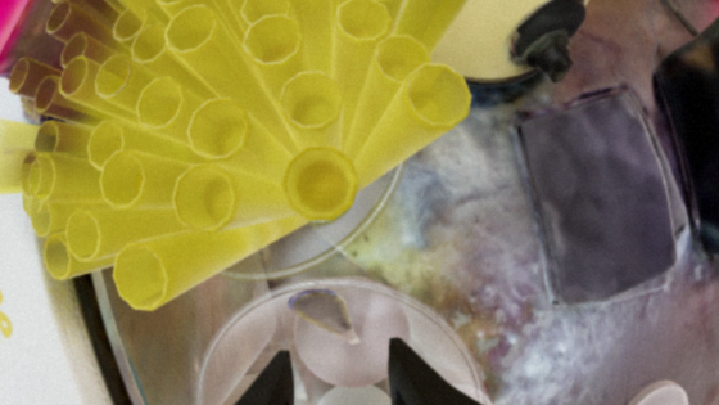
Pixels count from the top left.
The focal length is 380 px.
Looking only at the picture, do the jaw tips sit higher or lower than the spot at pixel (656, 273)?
Lower.
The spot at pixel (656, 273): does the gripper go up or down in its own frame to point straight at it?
Down.
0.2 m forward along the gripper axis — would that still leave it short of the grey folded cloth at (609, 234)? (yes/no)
No.
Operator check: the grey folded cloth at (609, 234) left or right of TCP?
Right.
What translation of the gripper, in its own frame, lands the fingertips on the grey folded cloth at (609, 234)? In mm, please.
206 mm right / 25 mm down / 126 mm forward.
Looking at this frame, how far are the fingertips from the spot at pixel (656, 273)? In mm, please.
Roughly 289 mm.
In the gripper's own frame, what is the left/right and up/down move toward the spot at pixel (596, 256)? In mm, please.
194 mm right / 40 mm down.
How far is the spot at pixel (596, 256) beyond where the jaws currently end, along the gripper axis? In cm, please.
Roughly 12.1 cm.
